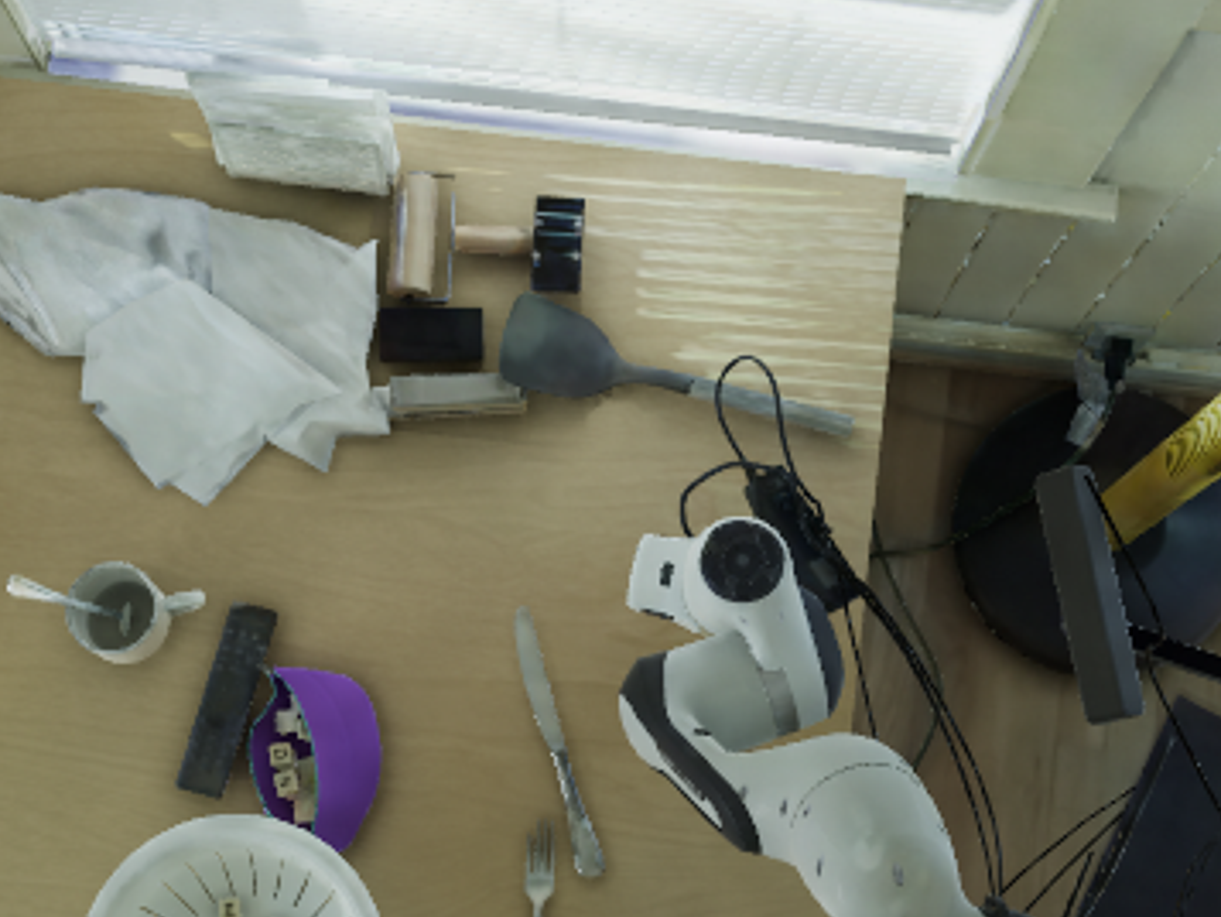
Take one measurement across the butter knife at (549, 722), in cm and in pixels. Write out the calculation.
True size: about 25.6 cm
Edge pixels: (519, 609), (593, 879)
Size in the image = sqrt((593 - 519)^2 + (879 - 609)^2) = 280 px
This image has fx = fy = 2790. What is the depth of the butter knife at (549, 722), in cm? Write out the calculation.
Distance from the camera = focal length * true size / size in the image = 2790 * 25.6 / 280 = 255.1 cm
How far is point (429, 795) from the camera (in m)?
2.544
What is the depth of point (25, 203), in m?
2.641
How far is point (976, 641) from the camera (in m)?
3.344
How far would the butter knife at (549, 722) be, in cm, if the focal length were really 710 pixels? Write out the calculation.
Distance from the camera = focal length * true size / size in the image = 710 * 25.6 / 280 = 64.9 cm
